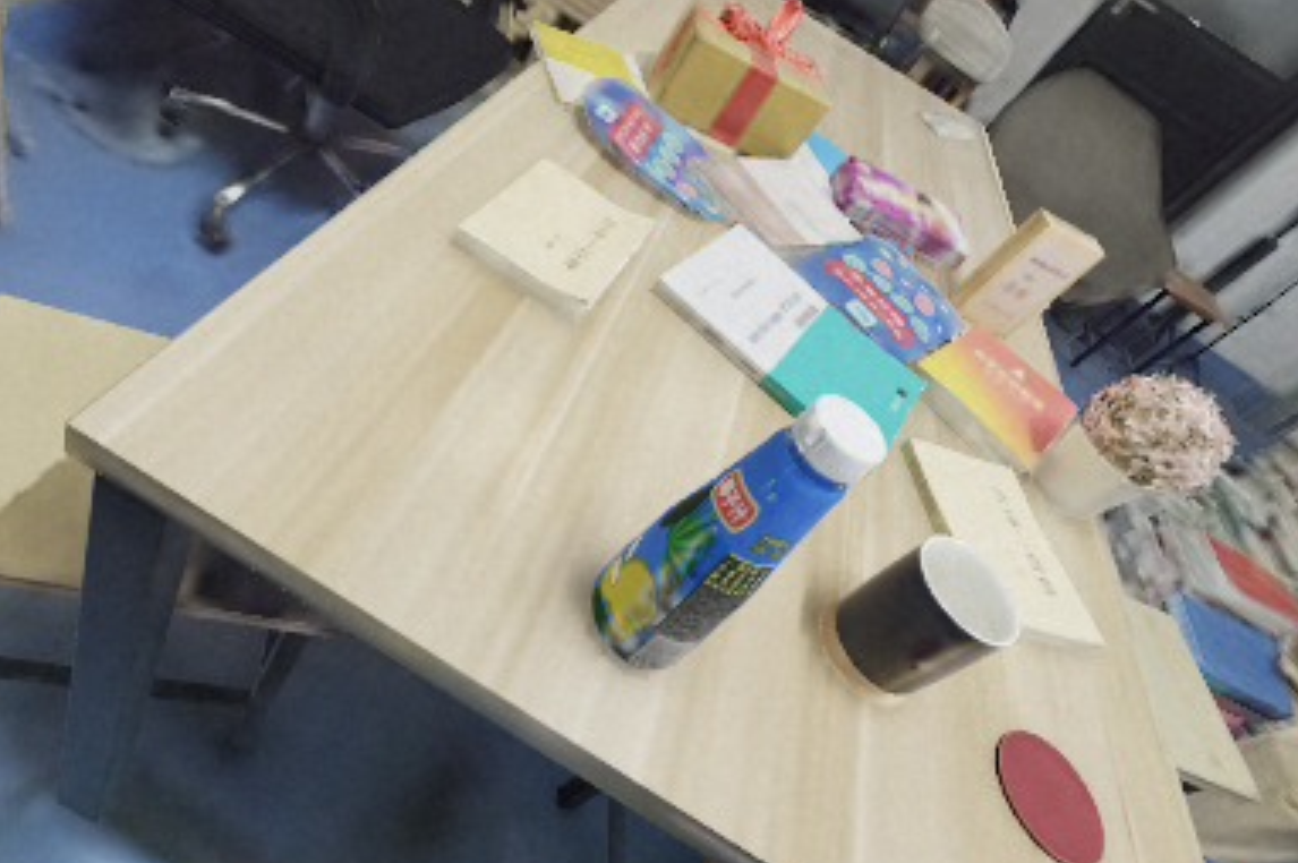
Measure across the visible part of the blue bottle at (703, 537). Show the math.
True size ≈ 6.6 cm
Opposite edges: (672, 503), (754, 593)
Size in pixels = √((754 − 672)² + (593 − 503)²) = 122 px
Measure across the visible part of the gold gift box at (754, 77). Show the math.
True size ≈ 23.4 cm
Opposite edges: (649, 74), (822, 79)
Size in pixels = √((822 − 649)² + (79 − 74)²) = 173 px
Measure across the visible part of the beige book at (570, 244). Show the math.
True size ≈ 13.8 cm
Opposite edges: (496, 194), (616, 275)
Size in pixels = √((616 − 496)² + (275 − 194)²) = 145 px
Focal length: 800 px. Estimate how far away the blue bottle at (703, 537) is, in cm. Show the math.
Depth = focal length × true size ÷ size in pixels = 800 × 6.6 ÷ 122 = 43.3 cm
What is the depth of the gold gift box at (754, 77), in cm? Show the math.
Depth = focal length × true size ÷ size in pixels = 800 × 23.4 ÷ 173 = 108.2 cm
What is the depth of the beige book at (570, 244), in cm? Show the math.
Depth = focal length × true size ÷ size in pixels = 800 × 13.8 ÷ 145 = 76.1 cm
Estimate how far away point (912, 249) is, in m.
1.144
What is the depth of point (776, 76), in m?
1.031
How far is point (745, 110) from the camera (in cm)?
106.5
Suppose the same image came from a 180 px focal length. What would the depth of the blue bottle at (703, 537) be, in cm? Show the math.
Depth = focal length × true size ÷ size in pixels = 180 × 6.6 ÷ 122 = 9.7 cm
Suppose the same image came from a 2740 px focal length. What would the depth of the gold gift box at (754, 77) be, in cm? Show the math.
Depth = focal length × true size ÷ size in pixels = 2740 × 23.4 ÷ 173 = 370.6 cm
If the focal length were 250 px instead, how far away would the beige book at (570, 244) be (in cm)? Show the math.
Depth = focal length × true size ÷ size in pixels = 250 × 13.8 ÷ 145 = 23.8 cm
